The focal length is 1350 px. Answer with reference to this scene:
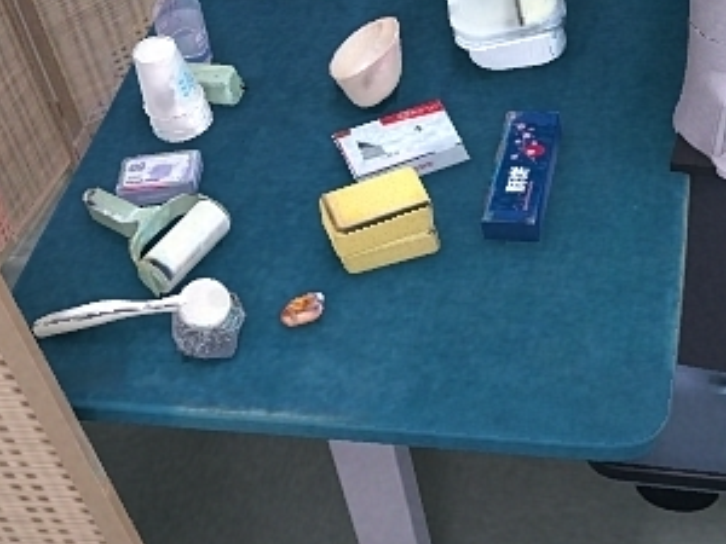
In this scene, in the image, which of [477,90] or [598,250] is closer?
[598,250]

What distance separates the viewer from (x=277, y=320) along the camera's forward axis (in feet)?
4.46

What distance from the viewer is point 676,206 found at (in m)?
1.38

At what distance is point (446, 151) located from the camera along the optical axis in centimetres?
145.9

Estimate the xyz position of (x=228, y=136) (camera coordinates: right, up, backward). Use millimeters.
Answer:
(-158, 159, -1574)

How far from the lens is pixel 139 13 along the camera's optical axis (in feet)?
8.65

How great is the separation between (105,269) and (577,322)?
0.51 metres

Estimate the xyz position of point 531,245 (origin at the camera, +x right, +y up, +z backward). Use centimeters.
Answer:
(17.0, 2.7, -137.4)

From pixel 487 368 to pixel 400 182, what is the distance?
0.22 metres

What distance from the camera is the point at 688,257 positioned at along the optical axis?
1520 millimetres

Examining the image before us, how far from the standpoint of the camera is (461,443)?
123.8 centimetres

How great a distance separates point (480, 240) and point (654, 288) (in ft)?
0.61

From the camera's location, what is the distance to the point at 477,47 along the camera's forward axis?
1.51 m

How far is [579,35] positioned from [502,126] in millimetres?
181

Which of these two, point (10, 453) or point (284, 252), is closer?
point (10, 453)

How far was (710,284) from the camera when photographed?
5.050ft

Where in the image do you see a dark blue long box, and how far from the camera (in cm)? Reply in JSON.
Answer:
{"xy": [538, 158], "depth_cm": 141.9}

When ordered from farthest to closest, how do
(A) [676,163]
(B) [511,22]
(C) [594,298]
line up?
1. (B) [511,22]
2. (A) [676,163]
3. (C) [594,298]
